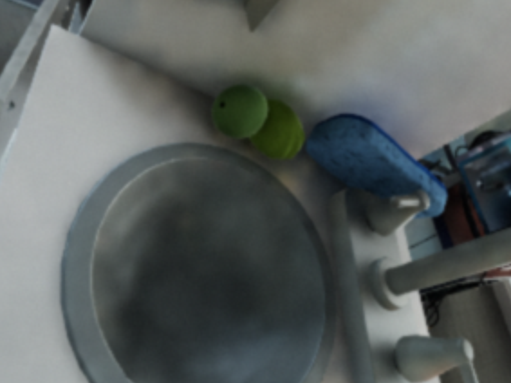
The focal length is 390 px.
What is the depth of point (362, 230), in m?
0.29
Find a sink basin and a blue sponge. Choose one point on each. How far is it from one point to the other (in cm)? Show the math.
Sink basin: pixel (210, 324), depth ≈ 26.4 cm
Blue sponge: pixel (358, 136), depth ≈ 26.6 cm
Offset across the image ≈ 16.2 cm
Depth offset = 26.6 - 26.4 = 0.2 cm
Straight-line distance = √(offset across the image² + depth offset²) = √(16.2² + 0.2²) = 16.2 cm
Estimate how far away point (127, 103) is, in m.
0.22
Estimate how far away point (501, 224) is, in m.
1.29
